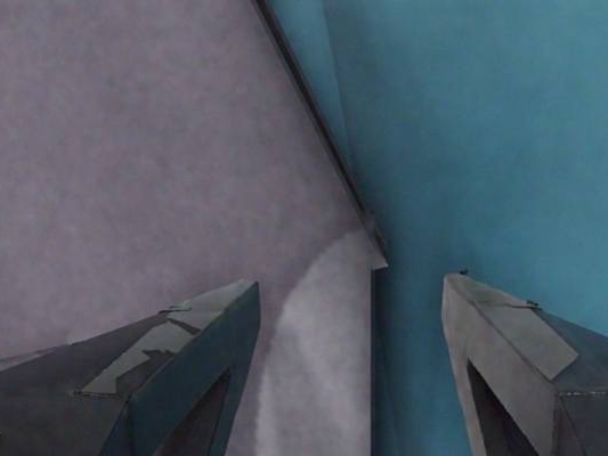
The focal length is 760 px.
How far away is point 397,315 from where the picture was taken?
18.8 centimetres

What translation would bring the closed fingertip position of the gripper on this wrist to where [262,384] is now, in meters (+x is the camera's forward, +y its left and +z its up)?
(0.015, 0.019, -0.022)

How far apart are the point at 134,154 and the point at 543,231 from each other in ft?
0.330

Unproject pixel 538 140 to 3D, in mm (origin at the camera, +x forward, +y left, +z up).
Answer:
(187, -59, 22)

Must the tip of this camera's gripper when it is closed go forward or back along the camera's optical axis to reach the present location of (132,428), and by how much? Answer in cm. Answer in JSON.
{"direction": "back", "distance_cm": 6.9}

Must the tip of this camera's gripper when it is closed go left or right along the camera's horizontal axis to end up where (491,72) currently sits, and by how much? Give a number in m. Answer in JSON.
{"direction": "right", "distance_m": 0.037}

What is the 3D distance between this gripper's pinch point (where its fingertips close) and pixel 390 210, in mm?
36

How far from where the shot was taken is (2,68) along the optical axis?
0.569 ft

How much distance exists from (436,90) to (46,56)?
93 mm

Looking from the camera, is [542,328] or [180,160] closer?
[542,328]

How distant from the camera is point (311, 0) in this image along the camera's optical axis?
0.189 meters

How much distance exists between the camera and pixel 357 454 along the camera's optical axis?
0.579ft

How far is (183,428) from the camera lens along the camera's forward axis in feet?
0.445

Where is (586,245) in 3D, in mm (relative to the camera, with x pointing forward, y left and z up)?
(187, -70, -4)

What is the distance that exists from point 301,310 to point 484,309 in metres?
0.053

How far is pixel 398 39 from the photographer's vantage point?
189 mm

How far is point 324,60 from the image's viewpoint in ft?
0.620

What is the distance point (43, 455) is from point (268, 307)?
0.093m

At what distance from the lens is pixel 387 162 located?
188mm

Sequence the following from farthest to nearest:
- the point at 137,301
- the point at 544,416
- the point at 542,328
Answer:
1. the point at 137,301
2. the point at 542,328
3. the point at 544,416

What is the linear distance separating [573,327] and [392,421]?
0.255 ft

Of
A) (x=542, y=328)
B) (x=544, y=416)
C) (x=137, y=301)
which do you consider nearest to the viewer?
(x=544, y=416)

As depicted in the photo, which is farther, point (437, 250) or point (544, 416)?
point (437, 250)

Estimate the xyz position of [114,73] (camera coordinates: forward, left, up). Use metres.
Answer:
(0.173, 0.043, 0.035)

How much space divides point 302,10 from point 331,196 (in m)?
0.051

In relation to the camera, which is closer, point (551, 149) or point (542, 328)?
point (542, 328)

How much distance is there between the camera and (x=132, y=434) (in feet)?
0.302
